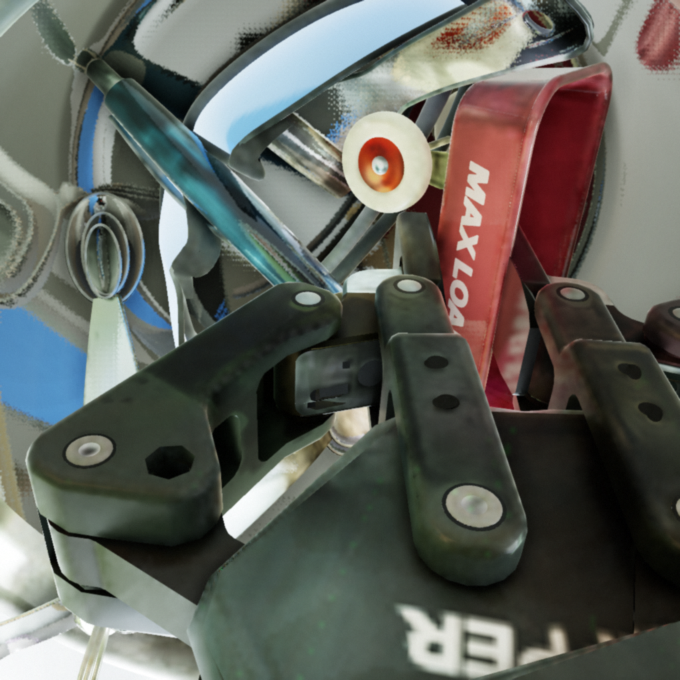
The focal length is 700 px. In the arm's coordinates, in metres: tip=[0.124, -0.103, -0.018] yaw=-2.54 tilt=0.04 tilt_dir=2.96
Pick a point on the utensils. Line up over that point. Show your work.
Utensils: pixel (101, 226)
Where the gripper would land: (430, 188)
Error right in the picture ≈ -0.091 m
Error up in the picture ≈ -0.009 m
Picture right, in the arm's axes = (cos(yaw), sin(yaw)) = (cos(-2.54), sin(-2.54)) = (-0.824, -0.566)
Picture up, in the arm's axes = (-sin(yaw), cos(yaw)) = (0.566, -0.824)
Move = error right × picture right + error up × picture up = -0.091 × (-0.824, -0.566) + (-0.009) × (0.566, -0.824) = (0.070, 0.059) m
Target = tip + move = (0.124, -0.103) + (0.070, 0.059) = (0.194, -0.044) m
Length of the move = √(0.070² + 0.059²) = 0.092 m
Lined up before the move (within 0.02 m)? 0.092 ≥ 0.02, so no
